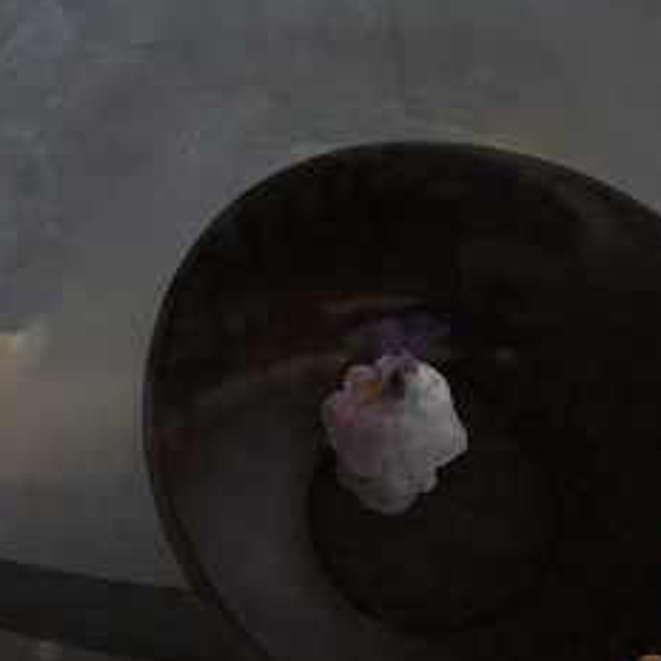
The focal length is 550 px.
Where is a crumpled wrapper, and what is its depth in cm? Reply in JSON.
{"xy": [383, 460], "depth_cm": 30.5}
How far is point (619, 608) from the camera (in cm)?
24.0
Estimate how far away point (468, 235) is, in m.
0.32
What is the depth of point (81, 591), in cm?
37.5
